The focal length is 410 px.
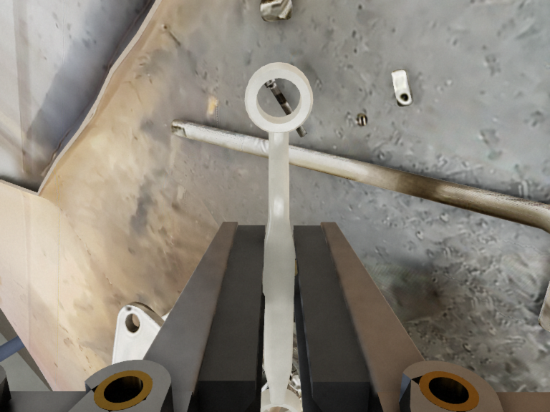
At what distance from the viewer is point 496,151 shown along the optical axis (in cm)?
22.4

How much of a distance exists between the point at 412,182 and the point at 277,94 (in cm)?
10.9

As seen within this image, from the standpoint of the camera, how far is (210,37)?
305mm

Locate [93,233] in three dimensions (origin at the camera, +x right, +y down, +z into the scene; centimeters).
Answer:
(-23.6, 3.6, 53.4)

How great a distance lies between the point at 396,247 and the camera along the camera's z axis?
0.927ft

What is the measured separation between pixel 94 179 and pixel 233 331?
46.6cm

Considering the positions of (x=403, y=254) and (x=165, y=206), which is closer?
(x=403, y=254)

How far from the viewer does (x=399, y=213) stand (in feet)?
0.891

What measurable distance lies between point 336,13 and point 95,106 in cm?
24.9

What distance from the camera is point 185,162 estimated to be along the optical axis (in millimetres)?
375

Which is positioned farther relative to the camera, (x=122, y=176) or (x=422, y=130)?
(x=122, y=176)

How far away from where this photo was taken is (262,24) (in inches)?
10.86

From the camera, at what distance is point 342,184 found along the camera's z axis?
0.946 ft

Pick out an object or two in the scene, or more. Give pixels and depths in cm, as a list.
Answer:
- pale grey wrench (278, 202): 9.5 cm
- small silver metal bracket (398, 74): 23.4 cm
- small dark bolt (268, 83): 28.1 cm

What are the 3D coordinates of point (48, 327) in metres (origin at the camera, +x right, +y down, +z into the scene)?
(-0.438, 0.236, 0.794)

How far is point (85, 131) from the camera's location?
1.364 ft

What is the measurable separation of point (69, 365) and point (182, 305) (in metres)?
0.886

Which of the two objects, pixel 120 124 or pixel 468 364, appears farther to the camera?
pixel 120 124
